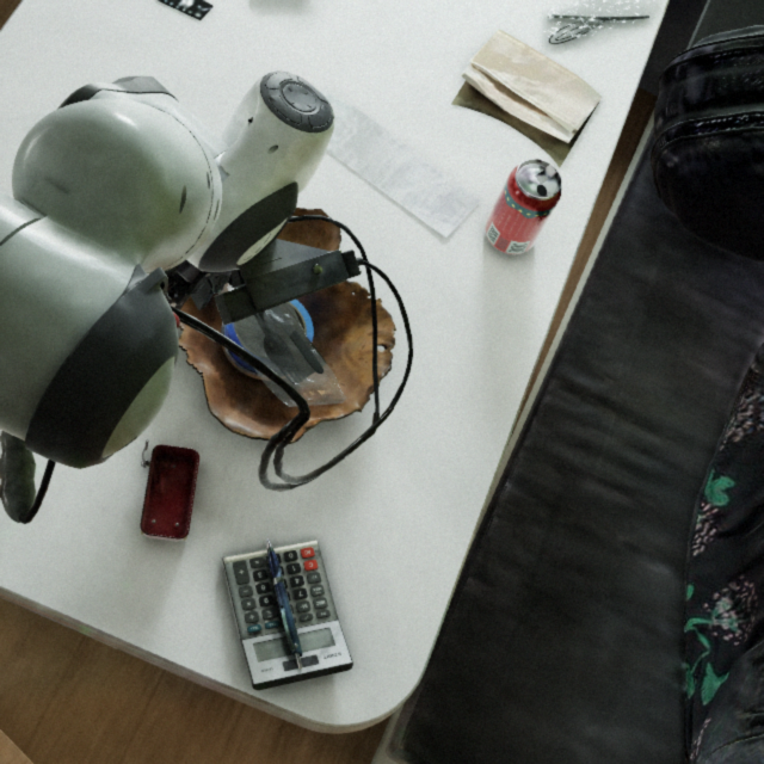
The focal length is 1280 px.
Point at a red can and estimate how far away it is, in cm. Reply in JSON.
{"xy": [522, 226], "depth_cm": 151.2}
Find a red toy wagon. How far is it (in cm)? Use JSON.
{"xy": [170, 506], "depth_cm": 132.2}
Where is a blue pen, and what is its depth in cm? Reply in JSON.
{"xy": [289, 629], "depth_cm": 128.2}
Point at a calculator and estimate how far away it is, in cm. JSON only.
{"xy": [262, 598], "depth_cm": 130.7}
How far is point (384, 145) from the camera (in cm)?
160.9
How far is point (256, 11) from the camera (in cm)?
166.4
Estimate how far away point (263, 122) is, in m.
1.05
